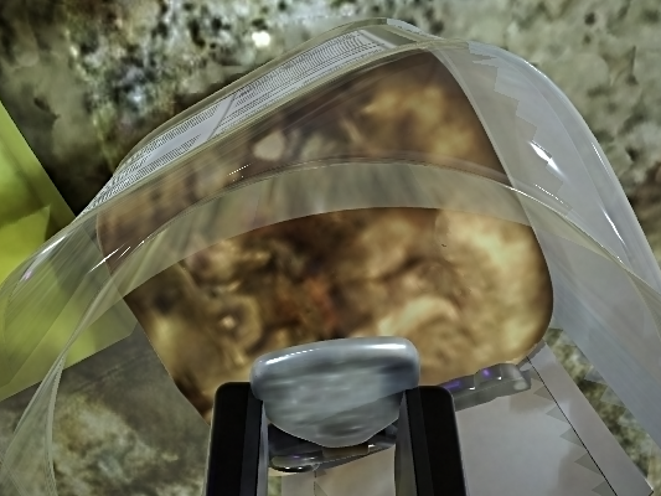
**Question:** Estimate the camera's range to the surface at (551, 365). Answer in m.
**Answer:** Roughly 0.229 metres.

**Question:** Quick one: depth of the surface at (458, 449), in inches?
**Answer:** 4.3 inches.

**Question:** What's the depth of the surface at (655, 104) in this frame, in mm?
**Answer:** 262 millimetres from the camera.

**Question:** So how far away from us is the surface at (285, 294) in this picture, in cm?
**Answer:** About 22.3 centimetres.

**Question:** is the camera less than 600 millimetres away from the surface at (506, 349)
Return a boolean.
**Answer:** True

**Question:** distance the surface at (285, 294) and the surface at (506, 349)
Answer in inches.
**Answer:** 2.6 inches or so.

